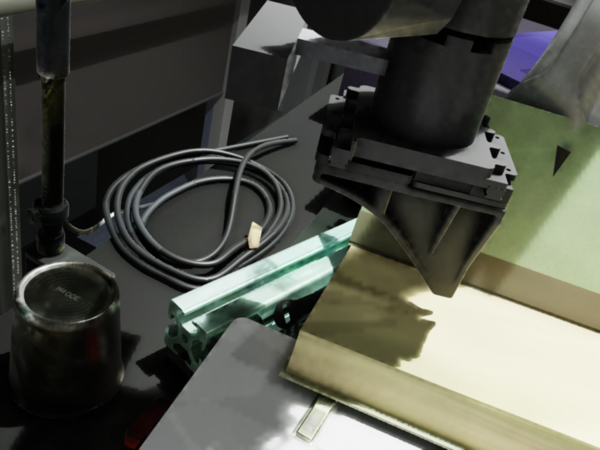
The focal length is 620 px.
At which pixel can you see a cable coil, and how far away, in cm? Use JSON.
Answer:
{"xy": [177, 160], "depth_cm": 62.0}

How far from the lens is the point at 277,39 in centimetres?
29.1

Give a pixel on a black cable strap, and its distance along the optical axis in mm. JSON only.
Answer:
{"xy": [309, 304], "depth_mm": 438}

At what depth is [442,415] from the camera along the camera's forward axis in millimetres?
332

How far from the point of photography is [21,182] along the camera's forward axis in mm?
1447

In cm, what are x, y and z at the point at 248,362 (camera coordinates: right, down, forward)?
(-3.0, 8.0, 35.8)

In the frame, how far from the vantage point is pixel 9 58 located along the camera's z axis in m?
1.25

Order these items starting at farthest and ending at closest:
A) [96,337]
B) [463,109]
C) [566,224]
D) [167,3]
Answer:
[167,3] > [566,224] > [96,337] > [463,109]

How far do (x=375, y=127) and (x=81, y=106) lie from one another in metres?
1.38

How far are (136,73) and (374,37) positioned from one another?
5.109 ft

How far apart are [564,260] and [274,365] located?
215 mm

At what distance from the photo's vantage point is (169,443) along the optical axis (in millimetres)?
305

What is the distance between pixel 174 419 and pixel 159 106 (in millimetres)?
1633

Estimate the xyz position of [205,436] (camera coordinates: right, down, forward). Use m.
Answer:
(-0.048, 0.107, 0.313)

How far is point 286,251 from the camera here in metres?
0.47

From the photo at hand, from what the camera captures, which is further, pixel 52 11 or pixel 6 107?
pixel 6 107

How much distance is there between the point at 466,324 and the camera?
389mm

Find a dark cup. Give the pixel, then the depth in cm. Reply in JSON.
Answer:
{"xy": [82, 357], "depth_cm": 34.9}

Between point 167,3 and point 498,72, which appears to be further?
point 167,3

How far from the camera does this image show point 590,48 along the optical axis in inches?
16.38
